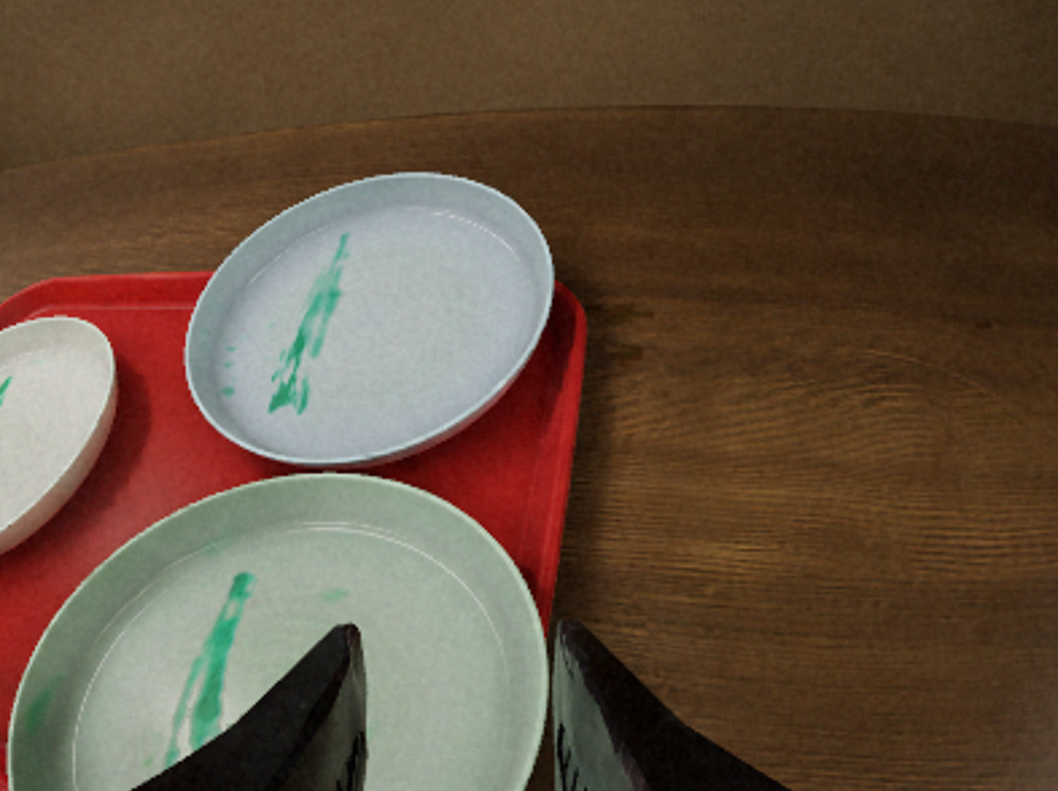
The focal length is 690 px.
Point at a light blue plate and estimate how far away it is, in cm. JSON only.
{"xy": [437, 316], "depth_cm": 33.2}
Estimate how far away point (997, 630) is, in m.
0.166
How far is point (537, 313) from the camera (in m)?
0.315
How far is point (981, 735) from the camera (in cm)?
14.3
